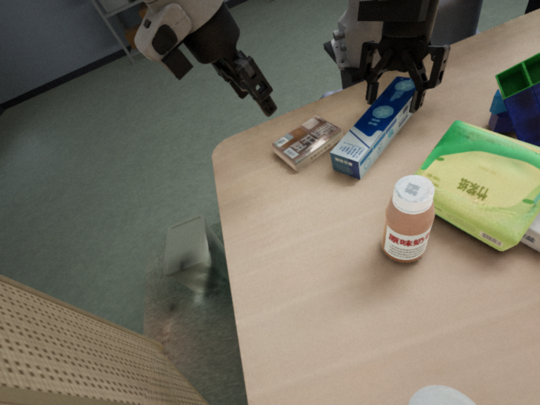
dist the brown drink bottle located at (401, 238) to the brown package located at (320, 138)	0.27 meters
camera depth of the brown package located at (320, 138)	0.55 meters
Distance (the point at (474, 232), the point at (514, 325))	0.11 meters
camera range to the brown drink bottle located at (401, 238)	0.34 meters
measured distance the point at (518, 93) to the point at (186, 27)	0.44 meters
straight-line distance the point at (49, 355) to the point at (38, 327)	0.10 meters
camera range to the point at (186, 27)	0.35 meters
